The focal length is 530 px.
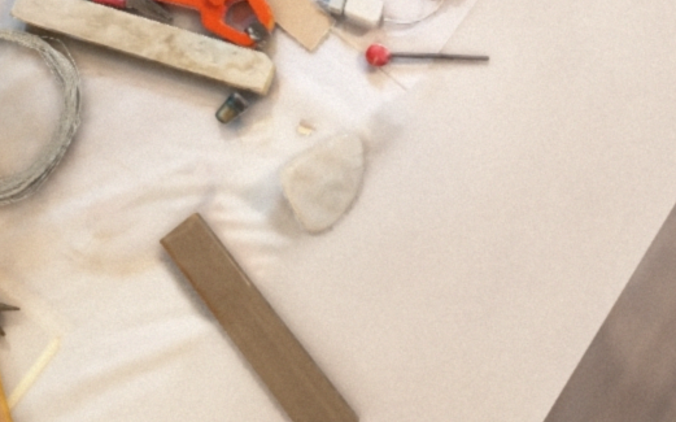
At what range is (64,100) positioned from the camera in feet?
2.084

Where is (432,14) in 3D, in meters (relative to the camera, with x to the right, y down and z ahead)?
(0.115, -0.244, 0.611)

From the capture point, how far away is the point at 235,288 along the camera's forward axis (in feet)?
2.109

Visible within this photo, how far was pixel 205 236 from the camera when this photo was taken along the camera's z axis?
0.639 metres

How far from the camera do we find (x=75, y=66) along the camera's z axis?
63.1 cm

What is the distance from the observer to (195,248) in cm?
64.1

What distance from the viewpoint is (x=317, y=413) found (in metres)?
0.650

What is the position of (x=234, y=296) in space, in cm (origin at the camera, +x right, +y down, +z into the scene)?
(-11.2, 8.2, 64.4)

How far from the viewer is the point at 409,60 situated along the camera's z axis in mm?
618

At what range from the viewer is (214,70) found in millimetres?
609

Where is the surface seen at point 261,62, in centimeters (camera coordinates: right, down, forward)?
(-8.8, -17.7, 60.4)

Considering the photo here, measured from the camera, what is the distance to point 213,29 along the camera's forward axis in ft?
1.997
